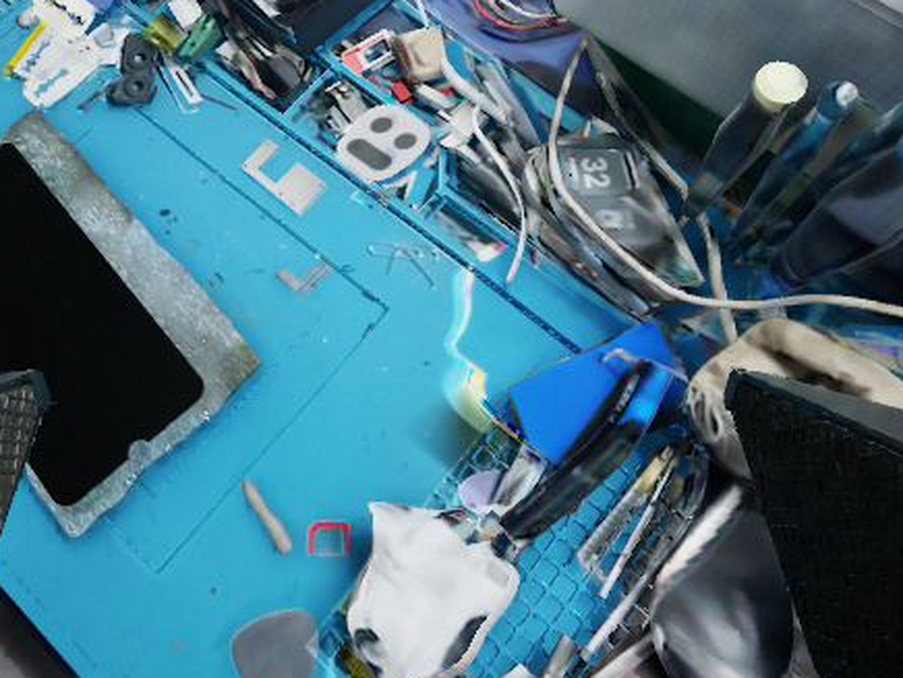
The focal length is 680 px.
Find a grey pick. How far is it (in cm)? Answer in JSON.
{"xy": [272, 660], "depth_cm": 25.4}
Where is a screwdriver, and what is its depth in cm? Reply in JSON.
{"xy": [825, 239], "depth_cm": 19.5}
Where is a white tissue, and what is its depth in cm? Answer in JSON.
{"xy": [433, 610], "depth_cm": 22.7}
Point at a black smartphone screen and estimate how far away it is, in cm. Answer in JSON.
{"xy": [54, 287], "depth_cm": 29.6}
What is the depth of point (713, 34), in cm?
22.8
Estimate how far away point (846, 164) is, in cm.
19.9
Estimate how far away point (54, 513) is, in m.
0.268
